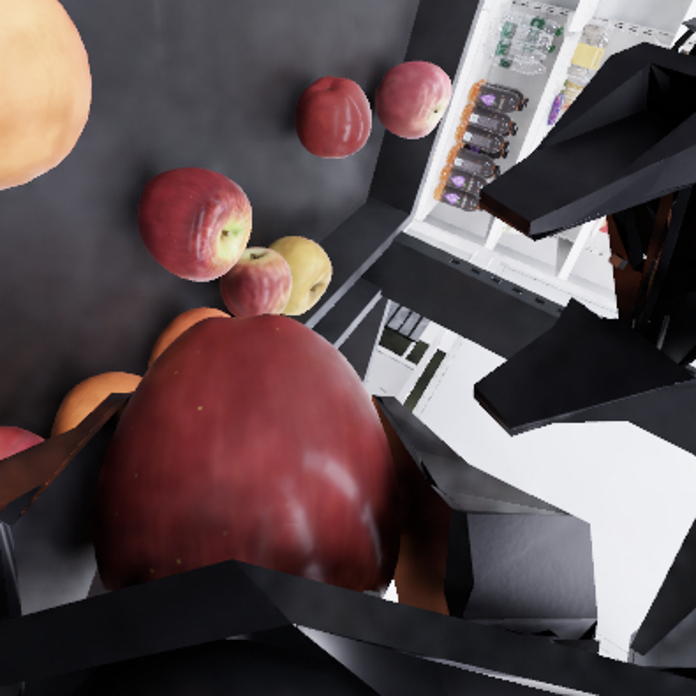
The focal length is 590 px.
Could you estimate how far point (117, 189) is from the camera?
0.373 metres

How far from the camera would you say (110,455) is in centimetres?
13.4

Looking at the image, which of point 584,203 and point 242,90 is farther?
point 242,90

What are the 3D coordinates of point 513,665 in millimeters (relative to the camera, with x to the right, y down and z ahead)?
(20, 39, 91)

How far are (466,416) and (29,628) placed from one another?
1617 mm

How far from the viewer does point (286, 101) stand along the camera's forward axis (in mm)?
519

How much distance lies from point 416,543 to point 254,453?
0.131 ft

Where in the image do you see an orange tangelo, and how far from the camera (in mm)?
(4, 88), 165 mm

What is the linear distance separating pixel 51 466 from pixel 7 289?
0.263 meters

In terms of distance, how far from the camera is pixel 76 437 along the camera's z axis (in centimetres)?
13.8

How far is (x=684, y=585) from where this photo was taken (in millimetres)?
1000

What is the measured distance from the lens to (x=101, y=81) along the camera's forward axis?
12.14 inches

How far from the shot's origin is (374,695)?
9.2 centimetres

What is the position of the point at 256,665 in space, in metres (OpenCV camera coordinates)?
(-0.013, 0.038, 0.083)

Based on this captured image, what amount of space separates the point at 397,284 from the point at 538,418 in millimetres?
684

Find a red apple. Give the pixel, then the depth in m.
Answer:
(416, 83), 0.660 m

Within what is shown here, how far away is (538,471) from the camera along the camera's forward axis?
159.0 centimetres

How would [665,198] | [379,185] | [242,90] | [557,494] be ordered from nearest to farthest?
[665,198], [242,90], [379,185], [557,494]

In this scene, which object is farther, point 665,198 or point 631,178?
point 665,198
